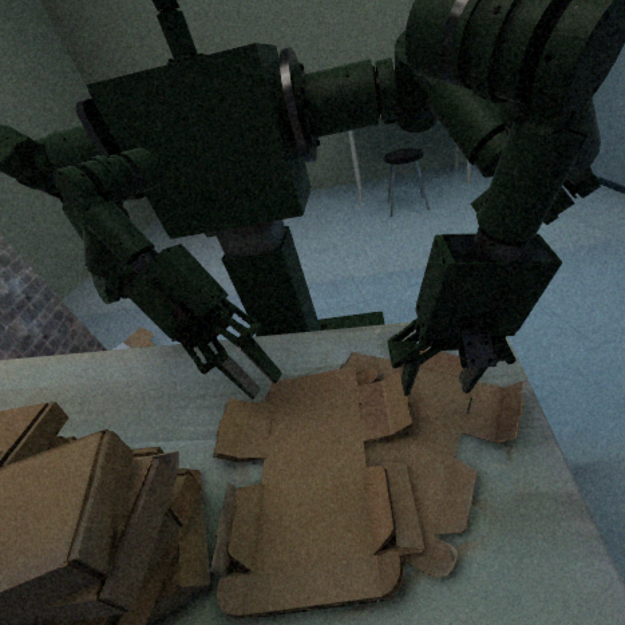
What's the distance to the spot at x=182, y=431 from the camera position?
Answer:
It's about 59.5 cm away.
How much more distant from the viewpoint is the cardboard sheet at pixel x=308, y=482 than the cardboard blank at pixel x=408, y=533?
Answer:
Approximately 8.2 cm.
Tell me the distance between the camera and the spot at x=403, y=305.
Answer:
It's roughly 182.6 cm from the lens.
